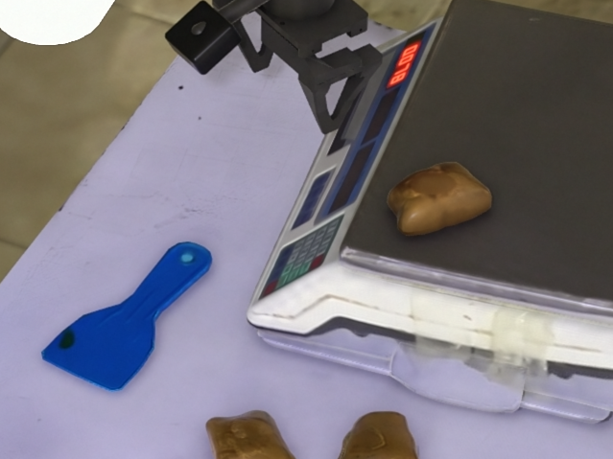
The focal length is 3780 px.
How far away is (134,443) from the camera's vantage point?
2897 mm

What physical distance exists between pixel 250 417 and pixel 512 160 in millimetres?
300

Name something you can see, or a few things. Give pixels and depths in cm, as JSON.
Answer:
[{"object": "white digital scale", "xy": [490, 97], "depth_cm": 303.8}, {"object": "brown dough portion", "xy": [432, 209], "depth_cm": 290.0}]

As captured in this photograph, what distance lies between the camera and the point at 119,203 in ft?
10.186

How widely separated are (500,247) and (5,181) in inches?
67.60

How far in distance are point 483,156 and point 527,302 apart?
0.163 metres

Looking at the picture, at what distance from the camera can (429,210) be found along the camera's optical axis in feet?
9.511

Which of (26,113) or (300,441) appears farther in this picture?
(26,113)

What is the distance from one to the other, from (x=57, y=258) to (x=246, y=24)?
0.340m

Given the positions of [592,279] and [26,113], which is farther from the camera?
[26,113]

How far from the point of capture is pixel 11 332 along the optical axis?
298.8 cm

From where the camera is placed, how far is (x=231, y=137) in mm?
3170

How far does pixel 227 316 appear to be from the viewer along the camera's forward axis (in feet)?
9.861

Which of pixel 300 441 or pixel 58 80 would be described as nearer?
pixel 300 441

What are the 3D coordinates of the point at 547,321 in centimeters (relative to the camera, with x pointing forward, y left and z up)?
(287.6, -18.3, -7.0)

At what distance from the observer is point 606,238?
2909 millimetres

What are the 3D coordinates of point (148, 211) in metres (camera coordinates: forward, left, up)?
(3.098, 0.129, 0.015)

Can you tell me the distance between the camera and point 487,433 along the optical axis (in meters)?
2.912
